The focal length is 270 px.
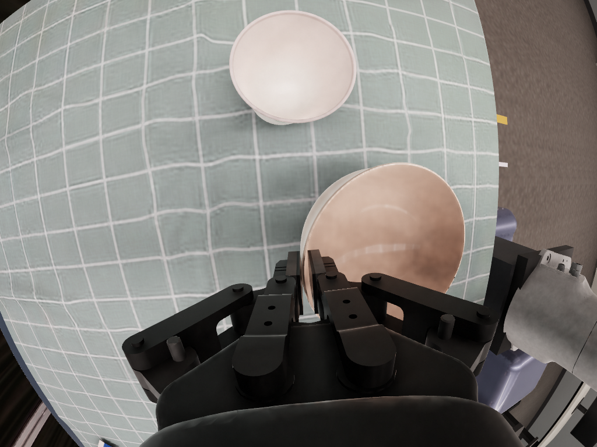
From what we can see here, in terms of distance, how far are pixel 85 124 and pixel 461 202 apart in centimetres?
38.8

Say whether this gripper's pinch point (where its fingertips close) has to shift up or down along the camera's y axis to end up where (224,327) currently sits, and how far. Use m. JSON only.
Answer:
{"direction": "down", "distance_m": 0.075}

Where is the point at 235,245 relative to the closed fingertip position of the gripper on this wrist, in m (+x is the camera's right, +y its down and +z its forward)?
(-0.058, -0.008, 0.073)

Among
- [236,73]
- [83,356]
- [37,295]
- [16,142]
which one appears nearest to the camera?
[236,73]

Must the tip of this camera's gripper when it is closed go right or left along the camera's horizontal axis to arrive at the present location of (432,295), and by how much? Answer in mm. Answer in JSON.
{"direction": "right", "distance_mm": 45}

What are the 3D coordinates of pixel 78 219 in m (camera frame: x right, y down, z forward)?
(-0.210, -0.004, 0.193)

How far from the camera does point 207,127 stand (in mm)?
200

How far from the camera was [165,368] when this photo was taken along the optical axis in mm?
68

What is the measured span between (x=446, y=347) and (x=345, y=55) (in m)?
0.159

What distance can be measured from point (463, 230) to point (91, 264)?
0.321 m

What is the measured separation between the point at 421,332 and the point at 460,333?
0.052ft

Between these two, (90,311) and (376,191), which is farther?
(90,311)

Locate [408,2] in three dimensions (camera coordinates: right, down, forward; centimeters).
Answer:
(11.9, -23.9, 19.9)

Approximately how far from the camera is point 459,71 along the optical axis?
22.4 centimetres

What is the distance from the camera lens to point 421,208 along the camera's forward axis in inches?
7.26

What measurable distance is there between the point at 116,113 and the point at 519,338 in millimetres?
575

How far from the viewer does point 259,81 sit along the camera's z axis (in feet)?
0.615

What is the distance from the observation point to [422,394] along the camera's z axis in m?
0.047

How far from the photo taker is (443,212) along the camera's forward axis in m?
0.169

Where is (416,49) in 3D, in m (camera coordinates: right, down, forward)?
(0.120, -0.177, 0.212)

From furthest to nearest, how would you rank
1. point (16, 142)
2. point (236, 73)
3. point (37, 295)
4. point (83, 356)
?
1. point (83, 356)
2. point (37, 295)
3. point (16, 142)
4. point (236, 73)

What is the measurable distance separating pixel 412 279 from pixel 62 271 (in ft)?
1.104

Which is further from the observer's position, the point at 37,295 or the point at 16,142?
the point at 37,295

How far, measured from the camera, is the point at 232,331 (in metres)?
0.109

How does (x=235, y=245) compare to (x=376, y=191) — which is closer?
(x=376, y=191)

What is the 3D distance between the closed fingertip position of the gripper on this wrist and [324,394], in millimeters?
100

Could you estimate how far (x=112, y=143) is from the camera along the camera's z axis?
0.186m
